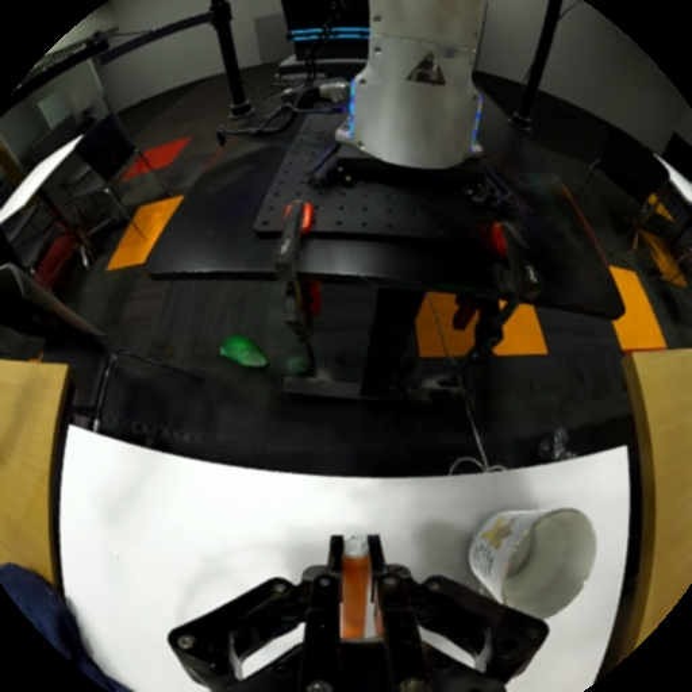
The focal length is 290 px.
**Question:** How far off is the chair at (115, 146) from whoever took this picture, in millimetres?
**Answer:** 968 millimetres

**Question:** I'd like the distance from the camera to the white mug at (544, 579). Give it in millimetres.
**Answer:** 154 millimetres

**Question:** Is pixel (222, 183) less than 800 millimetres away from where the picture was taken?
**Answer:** Yep

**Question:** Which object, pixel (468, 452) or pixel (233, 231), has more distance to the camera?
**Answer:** Pixel (468, 452)

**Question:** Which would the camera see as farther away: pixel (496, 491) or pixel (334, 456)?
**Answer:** Pixel (334, 456)

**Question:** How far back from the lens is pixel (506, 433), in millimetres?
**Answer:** 934 millimetres

